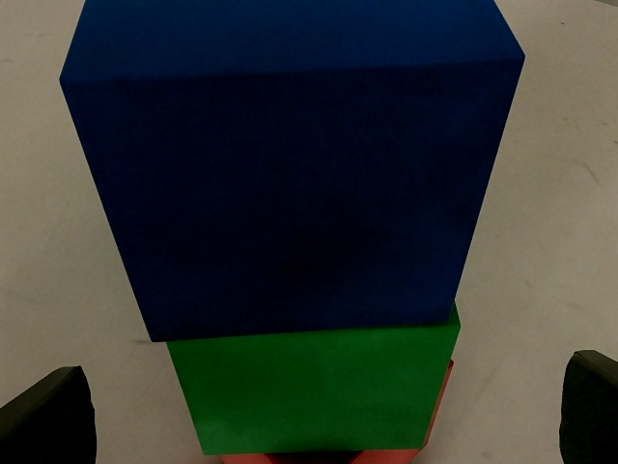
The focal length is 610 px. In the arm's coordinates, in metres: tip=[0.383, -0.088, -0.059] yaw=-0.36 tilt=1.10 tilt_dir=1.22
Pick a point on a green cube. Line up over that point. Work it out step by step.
Green cube: at (343, 413)
Going straight down, the gripper lands at: (323, 460)
Error right in the picture ≈ 0.003 m
Error up in the picture ≈ 0.002 m
Picture right, in the arm's axes = (cos(yaw), sin(yaw)) = (cos(-0.36), sin(-0.36)) = (0.936, -0.352)
Picture up, in the arm's axes = (-sin(yaw), cos(yaw)) = (0.352, 0.936)
Move = error right × picture right + error up × picture up = 0.003 × (0.936, -0.352) + 0.002 × (0.352, 0.936) = (0.004, 0.001) m
Goal = tip + move = (0.383, -0.088) + (0.004, 0.001) = (0.387, -0.087) m
Distance to move = √(0.004² + 0.001²) = 0.004 m
Already lined up (within 0.02 m)? 0.004 < 0.02, so yes
